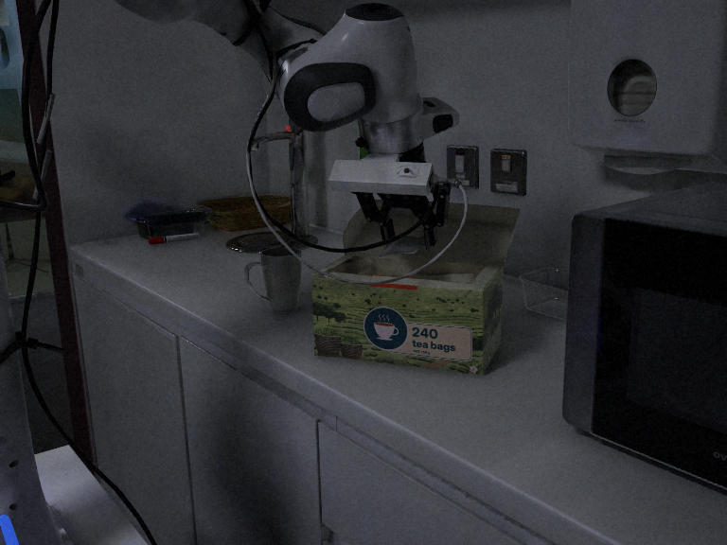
The spot at (485, 170) and the spot at (416, 488): which of them is farther from the lens?
=> spot at (485, 170)
The mug seen at (283, 290) and the spot at (447, 305): which of them is farther from the lens?
=> mug seen at (283, 290)
The spot at (184, 148) and the spot at (510, 225): which of them is farther from the lens?
=> spot at (184, 148)
Has the spot at (467, 429) got more than 20 inches of space between it and the camera? True or false?
=> true
Give the depth of the spot at (321, 114) relative to the camera. Give it in inches. Round it. Number only.
=> 36
